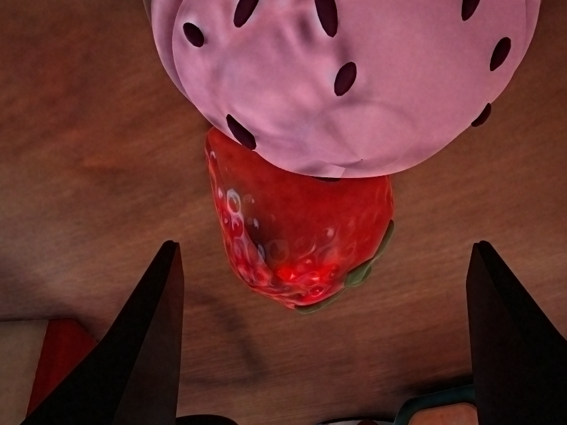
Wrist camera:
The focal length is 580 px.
Input: How much more distant than pixel <528, 91> is pixel <367, 303>, in cm?
Output: It's 9 cm farther away.
Input: In this photo, does pixel <264, 303> lie less than 9 cm from the point the shot was taken from? Yes or no?
Output: no
Input: Which is closest to the camera between pixel <456, 14> and pixel <22, 75>?
Output: I'd say pixel <456, 14>.
Input: Say the depth of pixel <85, 91>. Report lengths in cm.
Output: That's 12 cm.
Input: Report the depth value at pixel <517, 85>. Report lengths in cm.
Output: About 12 cm from the camera.
